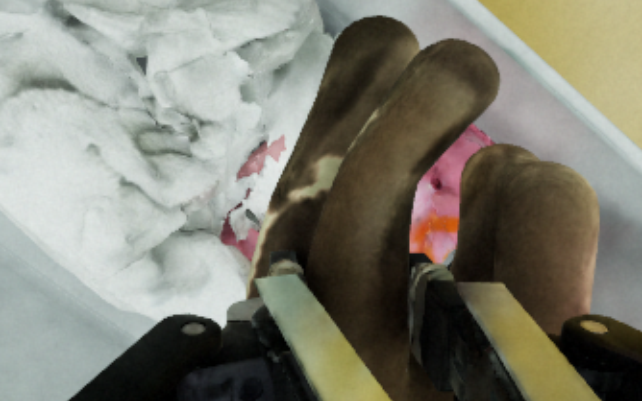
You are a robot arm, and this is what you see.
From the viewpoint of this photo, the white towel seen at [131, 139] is 28.6 centimeters away.
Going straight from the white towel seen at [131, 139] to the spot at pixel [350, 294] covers 18.4 centimeters.
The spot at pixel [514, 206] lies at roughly 17.2 centimeters from the camera.
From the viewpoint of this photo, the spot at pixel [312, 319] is 10.4 centimeters away.
